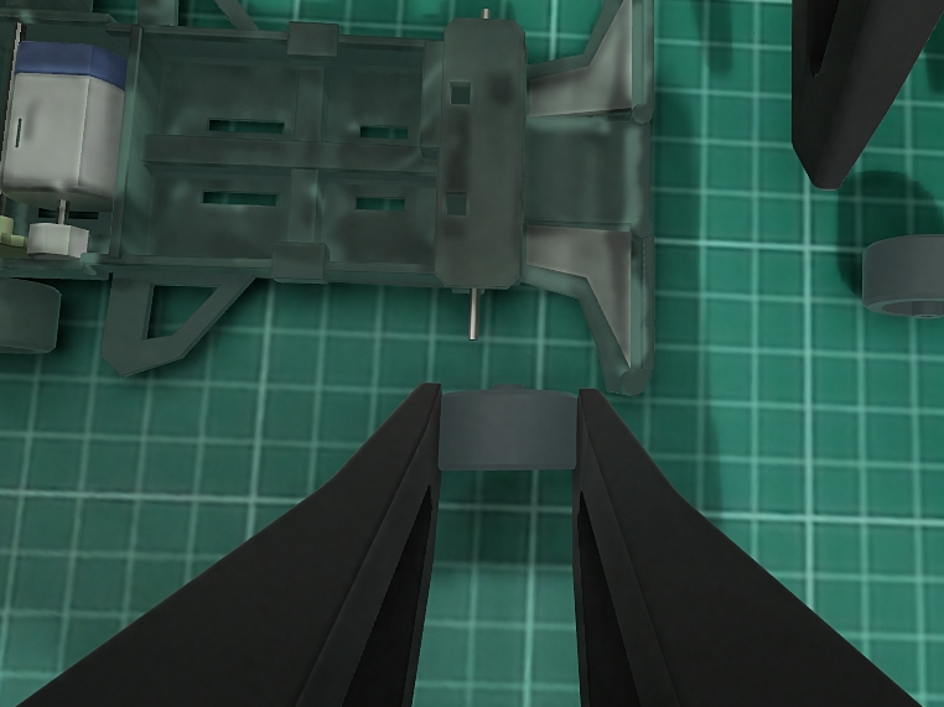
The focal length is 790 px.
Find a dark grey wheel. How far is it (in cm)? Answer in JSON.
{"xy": [487, 437], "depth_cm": 10.7}
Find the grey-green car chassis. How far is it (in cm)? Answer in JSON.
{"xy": [555, 192], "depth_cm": 14.6}
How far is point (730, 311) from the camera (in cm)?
14.9
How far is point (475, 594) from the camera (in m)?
0.140
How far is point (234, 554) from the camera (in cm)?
6.6
